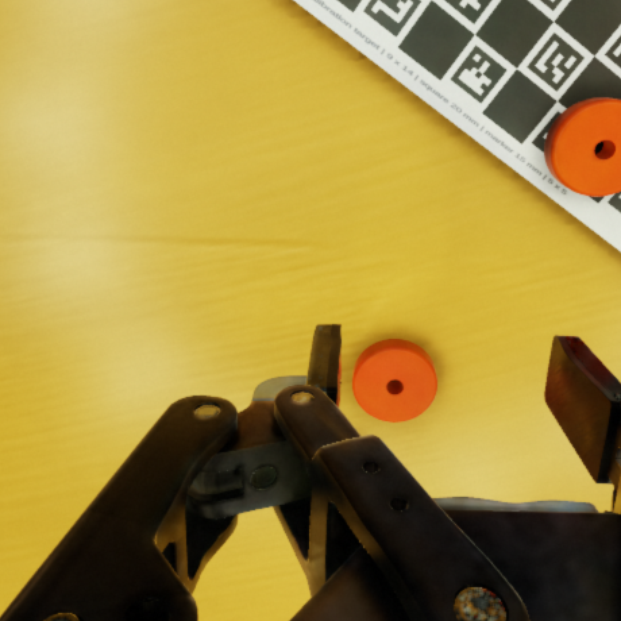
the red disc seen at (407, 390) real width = 36 millimeters.
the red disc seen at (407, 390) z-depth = 245 millimeters.
